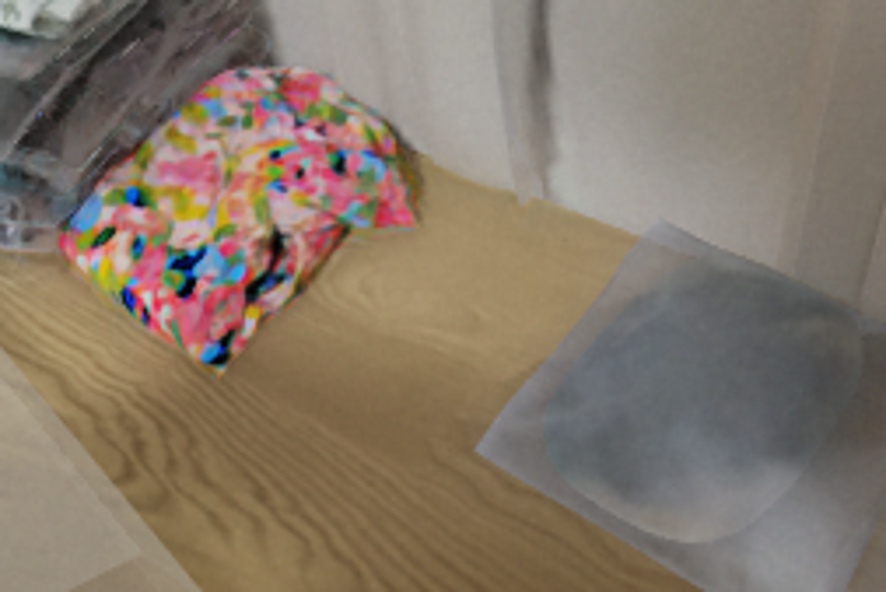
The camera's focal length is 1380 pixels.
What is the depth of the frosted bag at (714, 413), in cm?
78.4
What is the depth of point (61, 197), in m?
0.910
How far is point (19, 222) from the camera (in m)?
0.911
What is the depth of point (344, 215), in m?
0.931
